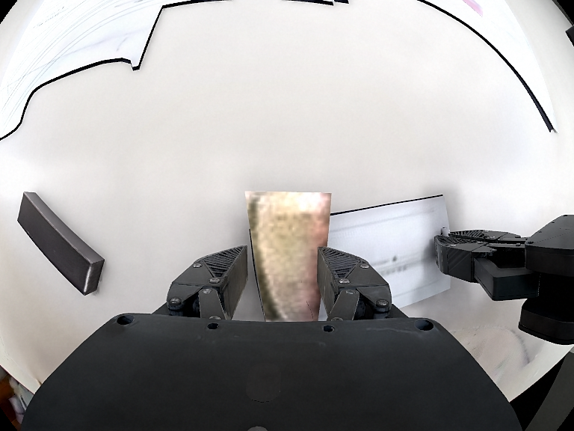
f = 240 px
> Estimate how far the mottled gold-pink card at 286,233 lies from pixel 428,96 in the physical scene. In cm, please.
Around 22.1 cm, point to point.
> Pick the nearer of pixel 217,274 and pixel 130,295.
Should be pixel 217,274.
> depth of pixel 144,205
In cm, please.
I'd say 19.3 cm.
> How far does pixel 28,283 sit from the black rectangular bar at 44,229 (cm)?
Straight line: 13.0 cm.
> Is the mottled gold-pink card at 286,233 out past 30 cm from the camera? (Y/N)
N
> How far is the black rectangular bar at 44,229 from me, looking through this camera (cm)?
16.2 cm from the camera.
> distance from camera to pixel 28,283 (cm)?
17.9 cm or so.
